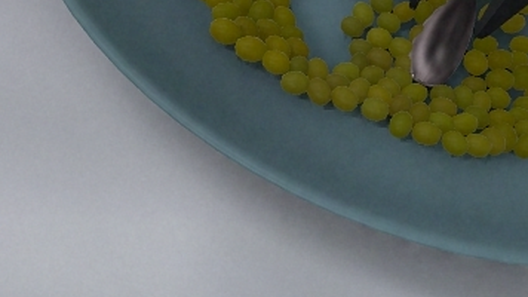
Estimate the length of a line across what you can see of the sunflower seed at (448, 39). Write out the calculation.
Actual size ≈ 1.0 cm
Edge pixels: (424, 23), (465, 50)
Apparent size = √((465 - 424)² + (50 - 23)²) = 49 px
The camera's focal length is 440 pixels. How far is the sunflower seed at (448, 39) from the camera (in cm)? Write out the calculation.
Distance from the camera = focal length × actual size / apparent size = 440 × 1.0 / 49 = 9.0 cm
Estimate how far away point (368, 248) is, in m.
0.079
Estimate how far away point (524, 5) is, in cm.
7.3
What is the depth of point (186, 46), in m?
0.072
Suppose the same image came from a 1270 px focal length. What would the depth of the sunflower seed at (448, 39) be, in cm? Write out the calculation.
Distance from the camera = focal length × actual size / apparent size = 1270 × 1.0 / 49 = 25.9 cm
